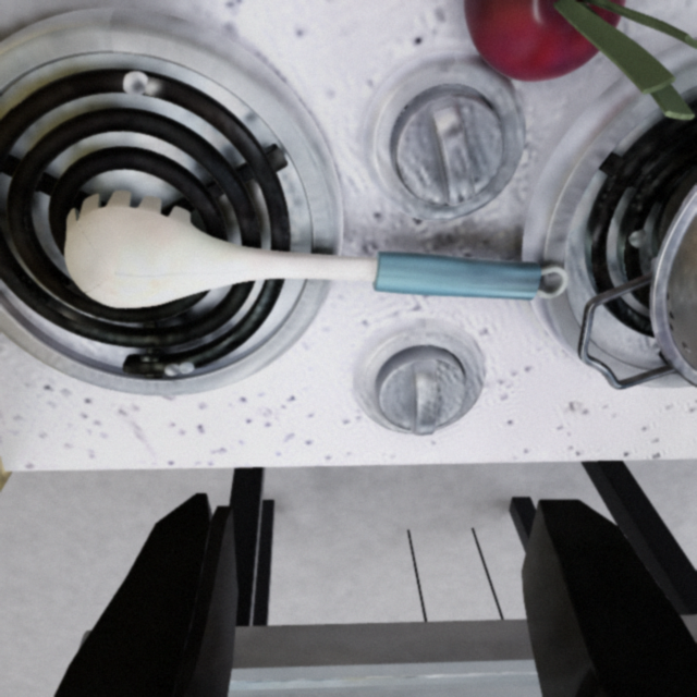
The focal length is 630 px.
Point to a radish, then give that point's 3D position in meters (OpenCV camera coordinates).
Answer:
[529,49], at (0.053, -0.088, 0.184)

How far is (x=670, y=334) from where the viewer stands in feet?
0.620

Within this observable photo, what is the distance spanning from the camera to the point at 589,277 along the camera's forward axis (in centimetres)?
22.4

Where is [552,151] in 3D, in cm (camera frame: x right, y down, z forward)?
(7.1, -6.8, 21.6)

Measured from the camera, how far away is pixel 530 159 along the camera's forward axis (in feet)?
0.712

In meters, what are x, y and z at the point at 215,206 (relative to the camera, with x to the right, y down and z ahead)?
(-0.043, -0.046, 0.201)

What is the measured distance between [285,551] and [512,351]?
0.999 metres

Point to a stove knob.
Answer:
(408, 379)

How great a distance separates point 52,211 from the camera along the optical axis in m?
0.197

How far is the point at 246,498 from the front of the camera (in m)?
0.716

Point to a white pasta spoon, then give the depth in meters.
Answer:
(132, 257), 0.185 meters

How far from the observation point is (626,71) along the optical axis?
5.56 inches

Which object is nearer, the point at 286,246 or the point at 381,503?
the point at 286,246

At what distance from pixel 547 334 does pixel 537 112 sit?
0.286 feet

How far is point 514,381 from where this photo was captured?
264mm

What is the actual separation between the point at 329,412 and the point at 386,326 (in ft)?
0.153

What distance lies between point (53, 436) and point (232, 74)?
16.7 cm

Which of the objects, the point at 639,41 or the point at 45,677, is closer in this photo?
the point at 639,41

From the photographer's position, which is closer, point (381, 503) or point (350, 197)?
point (350, 197)

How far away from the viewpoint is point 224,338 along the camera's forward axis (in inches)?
8.87

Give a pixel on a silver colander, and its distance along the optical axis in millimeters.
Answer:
(674, 276), 207 millimeters
